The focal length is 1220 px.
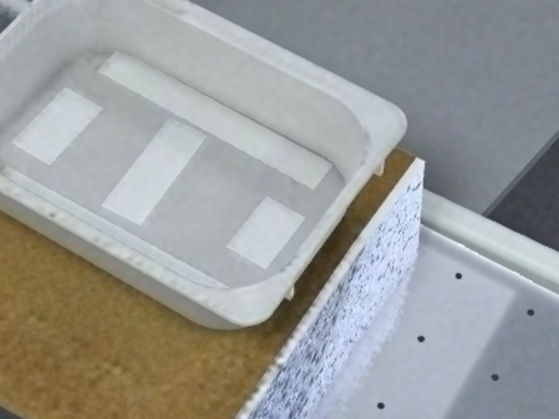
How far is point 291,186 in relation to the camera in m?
1.287

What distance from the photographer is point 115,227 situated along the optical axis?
4.126 ft

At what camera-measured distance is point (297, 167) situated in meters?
1.300

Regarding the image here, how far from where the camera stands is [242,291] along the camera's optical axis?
110.2 cm

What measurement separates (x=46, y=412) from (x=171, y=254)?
0.667 feet

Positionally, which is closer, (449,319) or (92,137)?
(92,137)

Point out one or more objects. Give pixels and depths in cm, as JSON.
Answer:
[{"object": "white plastic tub", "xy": [255, 179], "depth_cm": 129.2}]

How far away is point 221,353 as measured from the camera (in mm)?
1184

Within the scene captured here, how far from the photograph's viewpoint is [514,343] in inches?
55.15

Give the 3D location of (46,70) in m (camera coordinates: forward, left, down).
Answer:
(1.352, 0.255, -0.152)

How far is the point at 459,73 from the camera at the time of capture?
1.623 meters

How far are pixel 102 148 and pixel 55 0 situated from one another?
16.4 cm

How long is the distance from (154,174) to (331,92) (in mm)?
211

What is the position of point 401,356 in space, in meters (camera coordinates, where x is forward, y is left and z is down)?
(1.391, -0.141, 0.169)

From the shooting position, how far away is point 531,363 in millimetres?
1386

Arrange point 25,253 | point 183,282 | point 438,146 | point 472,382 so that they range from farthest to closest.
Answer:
point 438,146 → point 472,382 → point 25,253 → point 183,282

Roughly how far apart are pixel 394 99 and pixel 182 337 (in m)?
0.545

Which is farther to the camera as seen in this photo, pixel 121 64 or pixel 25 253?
pixel 121 64
